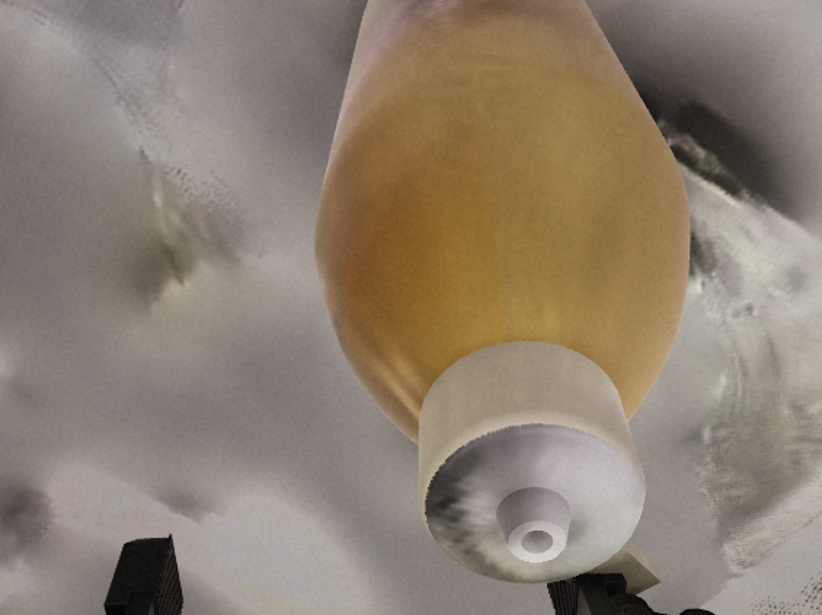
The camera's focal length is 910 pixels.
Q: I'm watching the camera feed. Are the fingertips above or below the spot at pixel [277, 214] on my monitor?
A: In the 2D image, the fingertips are below the spot at pixel [277, 214].
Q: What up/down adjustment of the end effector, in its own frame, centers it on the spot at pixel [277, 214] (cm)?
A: Move the gripper 2.5 cm down.
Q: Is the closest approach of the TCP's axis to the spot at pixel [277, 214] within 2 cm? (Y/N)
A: N
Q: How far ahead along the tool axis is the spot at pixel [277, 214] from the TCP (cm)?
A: Around 26.1 cm forward.
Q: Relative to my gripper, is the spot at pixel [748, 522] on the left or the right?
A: It's right for the spot at pixel [748, 522].
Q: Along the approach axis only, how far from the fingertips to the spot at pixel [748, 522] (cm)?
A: Roughly 25.5 cm ahead of the tips.
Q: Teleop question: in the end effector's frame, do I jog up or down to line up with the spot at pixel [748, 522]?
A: Move down.
